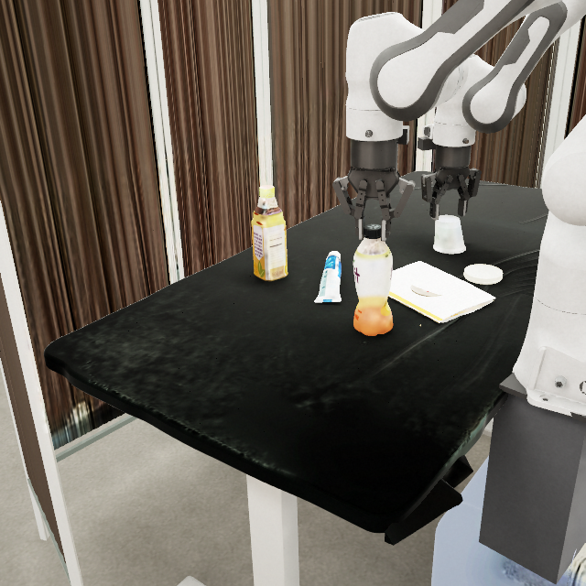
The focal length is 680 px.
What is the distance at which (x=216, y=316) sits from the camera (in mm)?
1286

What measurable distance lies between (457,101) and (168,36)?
0.750 meters

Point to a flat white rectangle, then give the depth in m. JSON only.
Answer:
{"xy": [452, 298], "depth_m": 1.299}

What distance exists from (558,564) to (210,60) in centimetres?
147.1

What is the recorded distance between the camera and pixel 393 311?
50.55 inches

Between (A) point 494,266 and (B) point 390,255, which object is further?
(A) point 494,266

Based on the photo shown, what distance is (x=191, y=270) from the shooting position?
195.6cm

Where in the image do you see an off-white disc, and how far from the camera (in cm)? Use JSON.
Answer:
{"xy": [480, 276], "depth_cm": 139.4}

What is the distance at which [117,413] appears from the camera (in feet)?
6.128

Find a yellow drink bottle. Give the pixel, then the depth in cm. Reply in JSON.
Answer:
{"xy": [264, 265], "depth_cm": 140.5}

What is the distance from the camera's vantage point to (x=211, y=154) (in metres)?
1.946

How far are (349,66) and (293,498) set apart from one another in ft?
2.456

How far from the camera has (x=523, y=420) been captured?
1.049 metres

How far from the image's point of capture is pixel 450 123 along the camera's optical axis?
55.49 inches

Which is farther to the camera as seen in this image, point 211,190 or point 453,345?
point 211,190

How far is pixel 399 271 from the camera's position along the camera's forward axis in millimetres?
1412

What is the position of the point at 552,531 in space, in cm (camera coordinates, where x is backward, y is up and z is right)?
(-108.1, -37.9, 41.2)

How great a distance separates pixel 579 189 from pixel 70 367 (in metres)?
0.818

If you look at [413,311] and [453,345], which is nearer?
[453,345]

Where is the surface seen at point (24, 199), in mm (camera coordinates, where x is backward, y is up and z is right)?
(-1503, 207, -593)
